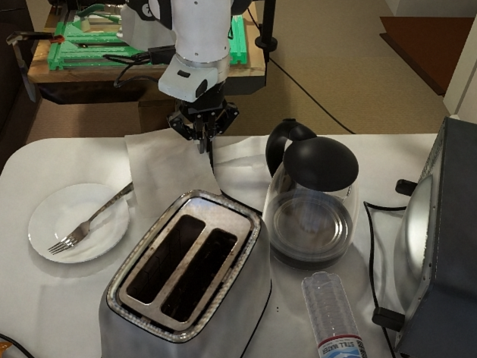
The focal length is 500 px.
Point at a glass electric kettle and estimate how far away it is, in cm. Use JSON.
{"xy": [321, 231], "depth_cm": 75.0}
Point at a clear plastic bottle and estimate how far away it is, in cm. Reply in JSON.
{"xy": [330, 306], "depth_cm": 72.8}
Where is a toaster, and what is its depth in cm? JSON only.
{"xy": [192, 315], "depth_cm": 57.7}
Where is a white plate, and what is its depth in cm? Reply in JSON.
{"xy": [108, 230], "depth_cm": 87.7}
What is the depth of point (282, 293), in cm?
80.4
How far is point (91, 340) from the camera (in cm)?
73.2
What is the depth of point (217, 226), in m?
0.675
